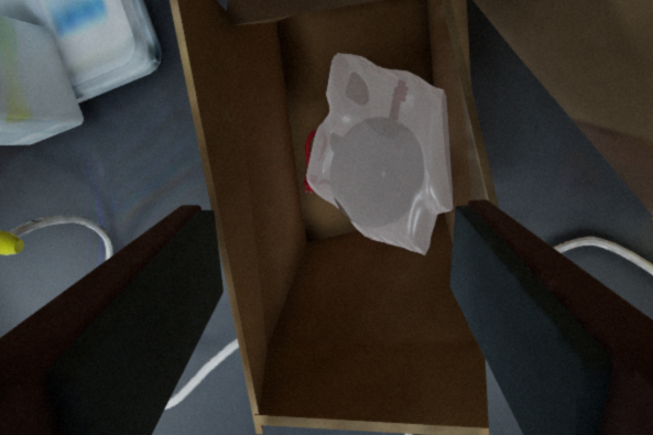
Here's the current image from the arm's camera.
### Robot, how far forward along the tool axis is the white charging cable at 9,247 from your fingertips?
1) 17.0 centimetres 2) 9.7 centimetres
2

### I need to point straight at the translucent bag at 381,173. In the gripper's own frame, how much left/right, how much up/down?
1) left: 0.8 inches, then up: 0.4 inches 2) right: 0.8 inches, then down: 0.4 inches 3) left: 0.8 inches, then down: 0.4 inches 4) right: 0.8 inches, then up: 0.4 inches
2

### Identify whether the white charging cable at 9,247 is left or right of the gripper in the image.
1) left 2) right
1

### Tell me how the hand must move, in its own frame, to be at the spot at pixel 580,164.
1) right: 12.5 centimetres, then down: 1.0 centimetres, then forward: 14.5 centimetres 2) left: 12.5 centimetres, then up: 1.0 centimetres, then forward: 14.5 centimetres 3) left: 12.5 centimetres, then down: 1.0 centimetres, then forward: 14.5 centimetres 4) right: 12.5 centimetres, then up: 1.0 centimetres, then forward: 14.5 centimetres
1

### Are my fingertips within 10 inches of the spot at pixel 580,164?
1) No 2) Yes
2

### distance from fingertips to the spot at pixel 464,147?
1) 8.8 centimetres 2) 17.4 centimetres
1

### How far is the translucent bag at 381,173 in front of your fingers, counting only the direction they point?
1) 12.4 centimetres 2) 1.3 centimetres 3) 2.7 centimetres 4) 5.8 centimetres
1

